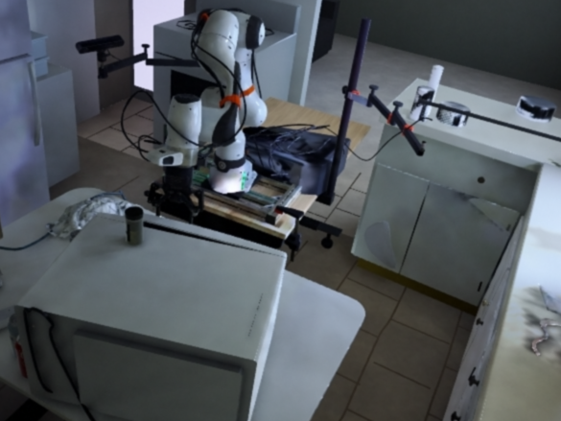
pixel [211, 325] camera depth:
1.14m
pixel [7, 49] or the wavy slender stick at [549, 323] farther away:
Pixel [7, 49]
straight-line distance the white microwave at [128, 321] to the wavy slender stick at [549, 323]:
1.10m
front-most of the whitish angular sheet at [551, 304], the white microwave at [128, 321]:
The white microwave
